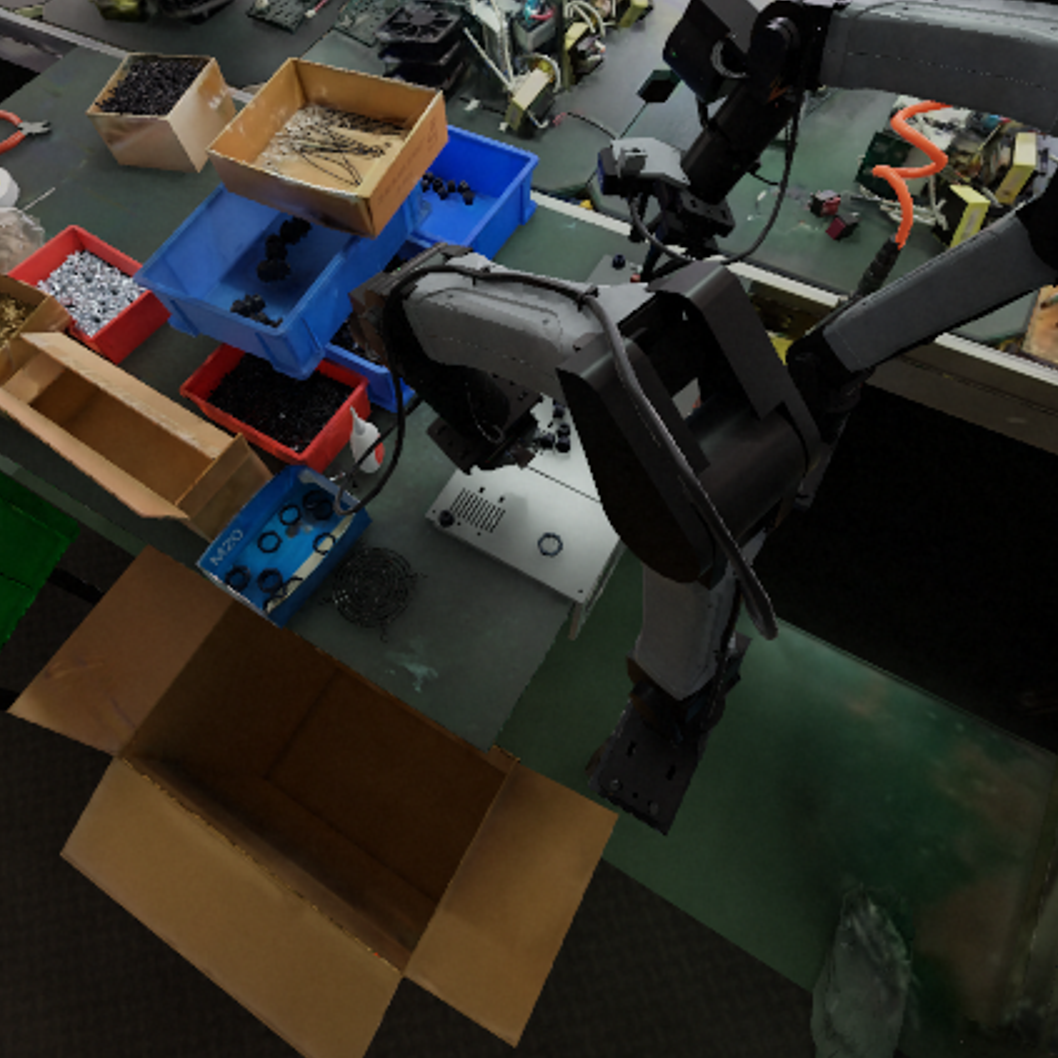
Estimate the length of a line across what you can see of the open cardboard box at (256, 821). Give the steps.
Real span ≈ 76.3 cm
Endpoints: (25, 689), (542, 986)
Apparent span = sqrt((542 - 25)^2 + (986 - 689)^2) = 596 px
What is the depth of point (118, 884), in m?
0.840
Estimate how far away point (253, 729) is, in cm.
121.2
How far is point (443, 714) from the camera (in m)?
0.651
